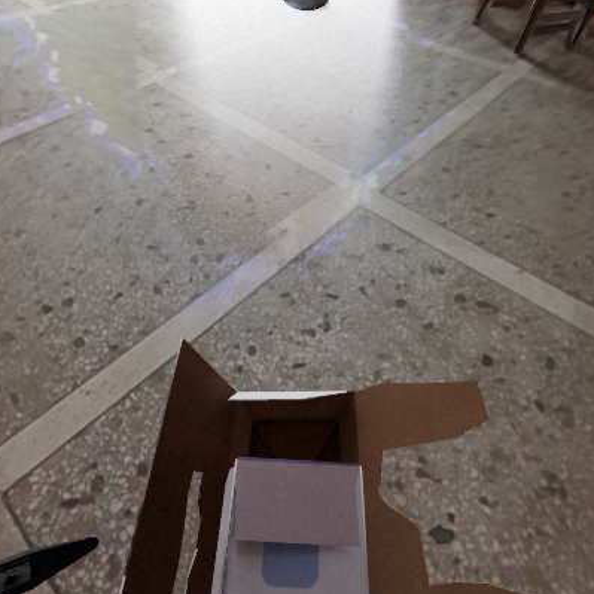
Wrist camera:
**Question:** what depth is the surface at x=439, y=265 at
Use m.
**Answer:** The distance from the camera to the surface at x=439, y=265 is 0.711 m.

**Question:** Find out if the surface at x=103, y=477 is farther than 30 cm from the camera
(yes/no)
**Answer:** Yes.

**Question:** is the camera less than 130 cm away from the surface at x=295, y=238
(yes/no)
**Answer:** Yes.

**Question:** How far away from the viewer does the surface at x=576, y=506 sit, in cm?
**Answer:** From where the picture was taken, the surface at x=576, y=506 is about 39.2 cm away.

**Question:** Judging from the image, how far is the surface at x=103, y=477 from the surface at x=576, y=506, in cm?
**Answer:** In the real scene, the surface at x=103, y=477 and the surface at x=576, y=506 are separated by 77.0 cm, point to point.

